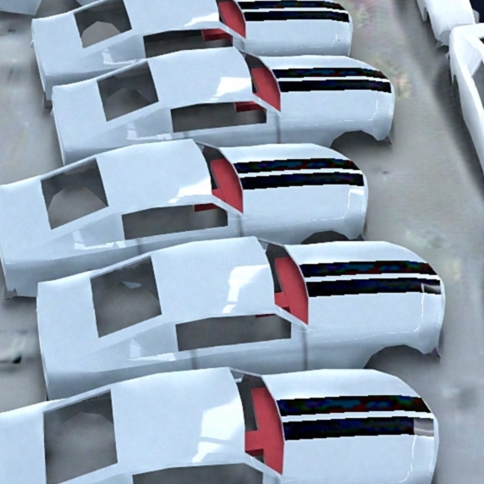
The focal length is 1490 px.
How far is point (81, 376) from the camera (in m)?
0.454
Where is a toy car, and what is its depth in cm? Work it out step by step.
Pixel: (363, 294)
Opposite edges: (38, 330), (444, 287)
Apparent size = √((444 − 38)² + (330 − 287)²) = 408 px
Actual size ≈ 13.1 cm
Depth = focal length × actual size / apparent size = 1490 × 13.1 / 408 = 47.8 cm
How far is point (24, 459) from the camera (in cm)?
41.8
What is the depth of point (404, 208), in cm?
55.4
